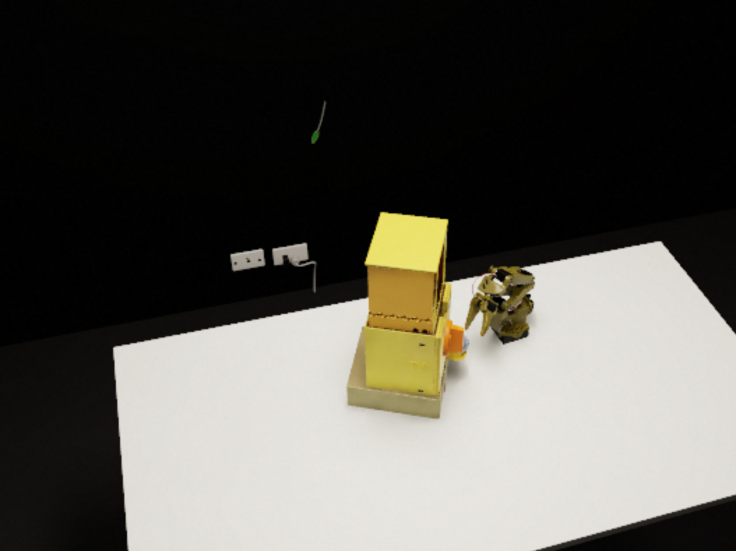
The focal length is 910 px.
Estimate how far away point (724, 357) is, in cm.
244.1
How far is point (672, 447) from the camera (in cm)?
220.6
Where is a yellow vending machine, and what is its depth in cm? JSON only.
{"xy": [412, 311], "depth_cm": 205.7}
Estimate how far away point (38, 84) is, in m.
2.842
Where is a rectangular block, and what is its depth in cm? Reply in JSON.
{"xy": [415, 403], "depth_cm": 222.9}
